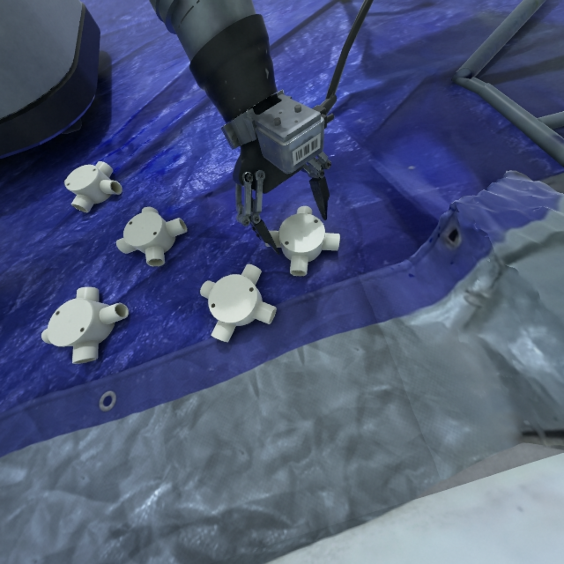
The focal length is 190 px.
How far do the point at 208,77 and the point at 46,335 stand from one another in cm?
38.3

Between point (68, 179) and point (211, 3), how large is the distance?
436 millimetres

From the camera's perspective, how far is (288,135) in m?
0.134

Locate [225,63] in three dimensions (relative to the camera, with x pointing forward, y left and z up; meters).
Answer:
(0.137, 0.042, 0.160)

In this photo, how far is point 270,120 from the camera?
0.145 meters

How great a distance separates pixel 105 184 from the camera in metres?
0.359

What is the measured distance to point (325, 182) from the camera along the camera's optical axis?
9.57 inches

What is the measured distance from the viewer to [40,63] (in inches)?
13.60

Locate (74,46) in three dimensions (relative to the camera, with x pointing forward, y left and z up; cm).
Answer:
(41.6, 46.2, 52.5)

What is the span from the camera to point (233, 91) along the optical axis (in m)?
0.150

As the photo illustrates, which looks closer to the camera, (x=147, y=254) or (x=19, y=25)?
(x=147, y=254)

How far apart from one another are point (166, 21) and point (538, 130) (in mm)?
543

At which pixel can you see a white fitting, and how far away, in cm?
(295, 232), 26.6 cm

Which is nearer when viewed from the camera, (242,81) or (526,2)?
(242,81)

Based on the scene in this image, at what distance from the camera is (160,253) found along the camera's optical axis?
0.302 meters

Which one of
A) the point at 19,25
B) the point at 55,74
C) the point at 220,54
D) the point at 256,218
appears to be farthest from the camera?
the point at 55,74

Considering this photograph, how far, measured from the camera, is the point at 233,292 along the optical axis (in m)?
0.247

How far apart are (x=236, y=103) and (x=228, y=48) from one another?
2.9cm
